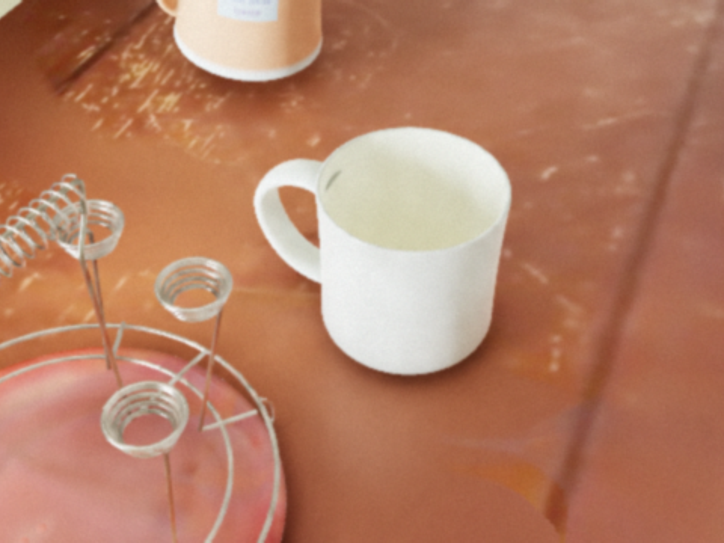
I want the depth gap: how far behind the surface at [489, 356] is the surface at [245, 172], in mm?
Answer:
103 millimetres.
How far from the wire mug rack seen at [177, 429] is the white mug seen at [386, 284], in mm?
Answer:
145 millimetres.
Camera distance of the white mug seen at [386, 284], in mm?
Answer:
455 millimetres.
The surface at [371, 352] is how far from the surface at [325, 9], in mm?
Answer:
353 millimetres.
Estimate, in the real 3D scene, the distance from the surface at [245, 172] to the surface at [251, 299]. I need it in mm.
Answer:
107 millimetres.
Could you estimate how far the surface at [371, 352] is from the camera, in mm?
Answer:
492 millimetres.
